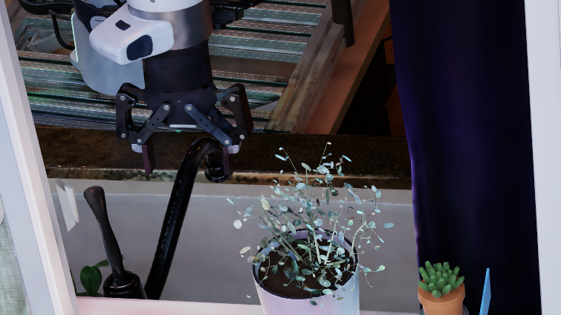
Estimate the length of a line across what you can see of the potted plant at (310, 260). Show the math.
Real size ≈ 10.3 cm
Endpoints: (252, 275), (356, 249)
Size in the image = √((356 − 252)² + (275 − 249)²) = 107 px
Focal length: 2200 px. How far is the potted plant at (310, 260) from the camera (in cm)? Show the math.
Depth = focal length × real size ÷ size in the image = 2200 × 10.3 ÷ 107 = 211.8 cm
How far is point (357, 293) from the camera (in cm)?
211.0
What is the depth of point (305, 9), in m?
3.136
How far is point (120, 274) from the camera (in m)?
2.324
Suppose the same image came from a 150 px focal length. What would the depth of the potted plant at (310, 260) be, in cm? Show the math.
Depth = focal length × real size ÷ size in the image = 150 × 10.3 ÷ 107 = 14.4 cm
